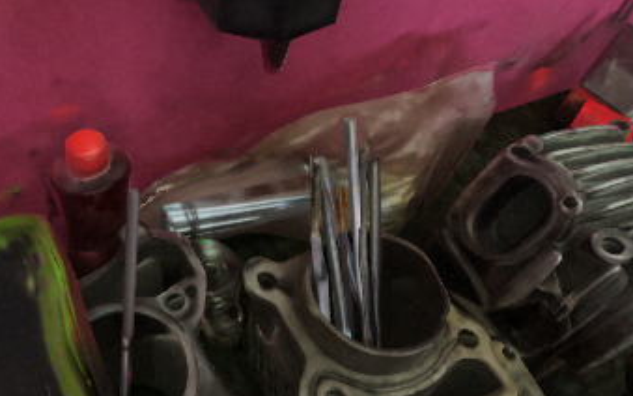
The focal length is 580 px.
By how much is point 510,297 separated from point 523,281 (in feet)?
0.034

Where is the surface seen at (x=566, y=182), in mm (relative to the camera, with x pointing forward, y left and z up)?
(318, -113, 8)

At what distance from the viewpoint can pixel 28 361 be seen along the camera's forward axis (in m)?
0.226

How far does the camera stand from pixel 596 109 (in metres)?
0.473

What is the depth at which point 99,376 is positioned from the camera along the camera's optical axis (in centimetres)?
20.8

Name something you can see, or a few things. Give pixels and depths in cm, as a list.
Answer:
- grey rod (133, 245): 21.9 cm
- thin metal rod (376, 240): 29.2 cm
- long chrome socket (284, 193): 34.6 cm
- cylinder block (325, 368): 27.3 cm

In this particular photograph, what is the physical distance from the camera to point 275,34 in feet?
0.744

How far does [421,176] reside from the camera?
380 mm

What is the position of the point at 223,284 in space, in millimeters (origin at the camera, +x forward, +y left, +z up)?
(322, 55, -49)

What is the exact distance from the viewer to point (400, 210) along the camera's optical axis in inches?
15.04

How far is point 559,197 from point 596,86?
193 mm

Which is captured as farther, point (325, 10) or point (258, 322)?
point (258, 322)

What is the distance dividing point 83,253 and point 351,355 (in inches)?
5.68

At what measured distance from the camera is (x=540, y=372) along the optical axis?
340 mm

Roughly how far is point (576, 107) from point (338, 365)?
31.6 centimetres

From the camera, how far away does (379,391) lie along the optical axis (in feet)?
0.898
